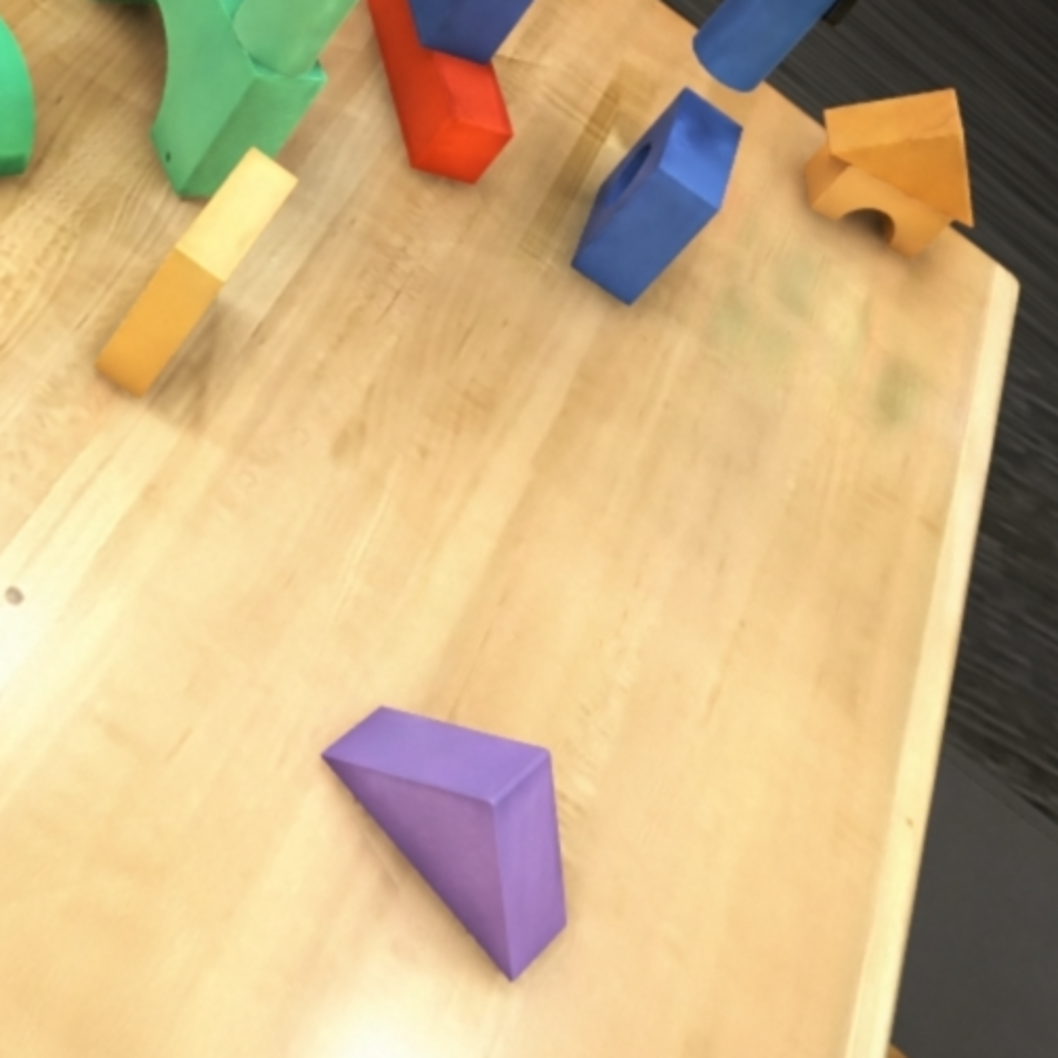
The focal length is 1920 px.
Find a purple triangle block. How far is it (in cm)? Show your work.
Location: (395, 767)
Edge pixels: (398, 709), (566, 910)
Apparent size = √((566 - 398)² + (910 - 709)²) = 262 px
Actual size ≈ 9.4 cm
Distance from the camera = focal length × actual size / apparent size = 1920 × 9.4 / 262 = 68.9 cm
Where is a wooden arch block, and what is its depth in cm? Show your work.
Location: (916, 223)
Edge pixels: (804, 166), (929, 241)
Apparent size = √((929 - 804)² + (241 - 166)²) = 146 px
Actual size ≈ 8.4 cm
Distance from the camera = focal length × actual size / apparent size = 1920 × 8.4 / 146 = 110.5 cm
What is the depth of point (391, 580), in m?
0.752
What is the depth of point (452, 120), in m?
0.889
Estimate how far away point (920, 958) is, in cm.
221.4
